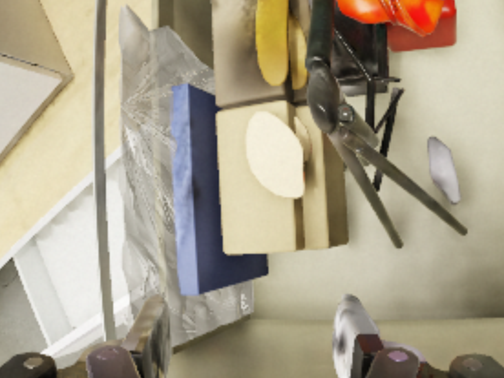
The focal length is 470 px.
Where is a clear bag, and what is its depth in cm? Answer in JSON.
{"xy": [165, 243], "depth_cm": 36.8}
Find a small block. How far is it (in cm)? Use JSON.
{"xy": [446, 174], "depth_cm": 36.0}
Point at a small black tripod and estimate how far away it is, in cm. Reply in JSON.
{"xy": [353, 139], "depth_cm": 28.5}
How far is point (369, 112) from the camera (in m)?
0.363
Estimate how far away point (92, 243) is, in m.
0.987
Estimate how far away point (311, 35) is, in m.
0.283
